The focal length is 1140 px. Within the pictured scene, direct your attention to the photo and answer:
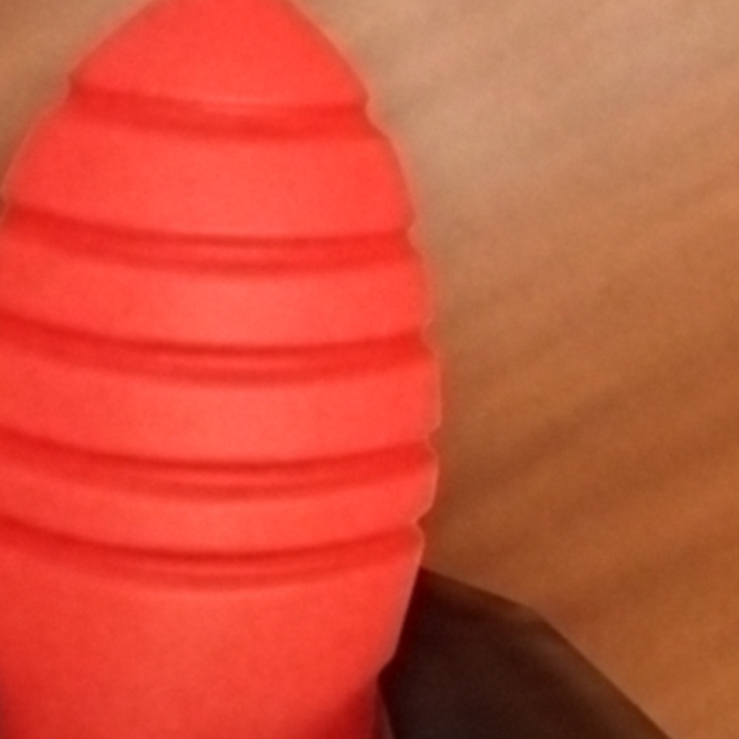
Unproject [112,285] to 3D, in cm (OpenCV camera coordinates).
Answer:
(-1.2, -0.4, 5.0)

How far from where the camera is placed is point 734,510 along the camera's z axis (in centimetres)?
10.9

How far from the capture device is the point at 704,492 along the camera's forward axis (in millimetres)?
108

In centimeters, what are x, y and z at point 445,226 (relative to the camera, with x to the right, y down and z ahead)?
(0.6, -1.3, 10.0)

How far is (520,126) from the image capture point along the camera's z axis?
9.8 cm

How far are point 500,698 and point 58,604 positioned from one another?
0.02 m

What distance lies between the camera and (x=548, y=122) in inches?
3.87

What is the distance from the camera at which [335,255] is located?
53 millimetres

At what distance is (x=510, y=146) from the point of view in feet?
0.32

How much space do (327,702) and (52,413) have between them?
1.9 centimetres

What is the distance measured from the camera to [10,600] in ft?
0.17

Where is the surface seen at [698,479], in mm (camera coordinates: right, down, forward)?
(30, 10, 108)

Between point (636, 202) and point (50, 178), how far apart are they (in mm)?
62

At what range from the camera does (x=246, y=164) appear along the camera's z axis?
51 millimetres

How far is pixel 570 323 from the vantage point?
103 millimetres
